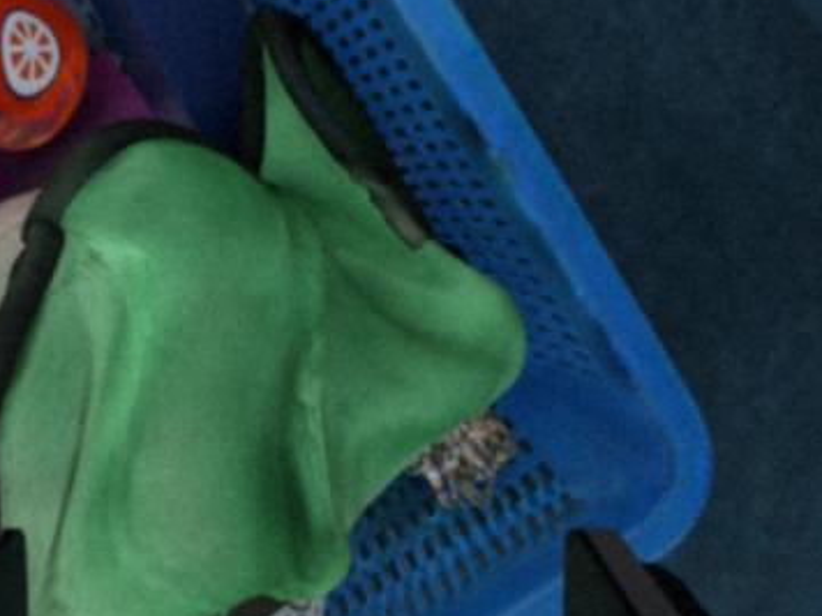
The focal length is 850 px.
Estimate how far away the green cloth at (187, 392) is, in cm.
23.5
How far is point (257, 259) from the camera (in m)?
0.227
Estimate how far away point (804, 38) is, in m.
0.382
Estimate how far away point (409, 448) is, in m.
0.271
